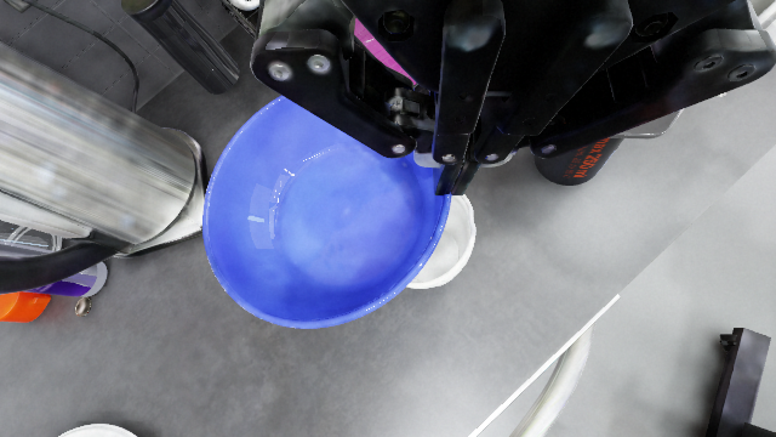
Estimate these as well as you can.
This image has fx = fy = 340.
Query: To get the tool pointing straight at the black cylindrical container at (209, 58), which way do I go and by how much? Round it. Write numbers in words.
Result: Ten inches to the left; ten inches up
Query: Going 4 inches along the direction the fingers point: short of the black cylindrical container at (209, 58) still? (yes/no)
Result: Yes
